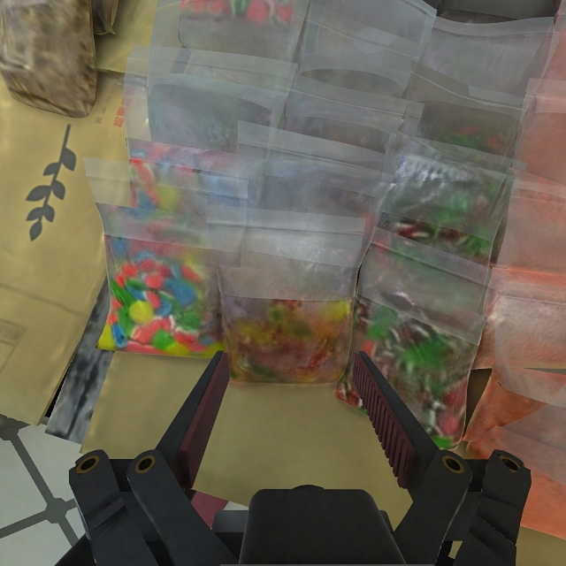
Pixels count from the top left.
fingers to the spot at [300, 375] forward along the gripper's pointing direction - 5.4 centimetres
fingers to the spot at [96, 154] forward along the gripper's pointing direction - 18.9 centimetres
fingers to the spot at [420, 395] forward along the gripper's pointing direction - 3.5 centimetres
the spot at [420, 395] left or right of hand - right
wrist-cam TCP alignment to the spot at [300, 375] - 1.3 centimetres to the right, 5.9 centimetres down
required vertical fingertip shift to the spot at [420, 395], wrist frame - 6.8 centimetres down
the spot at [96, 154] horizontal offset from tool tip - 25.7 centimetres to the left
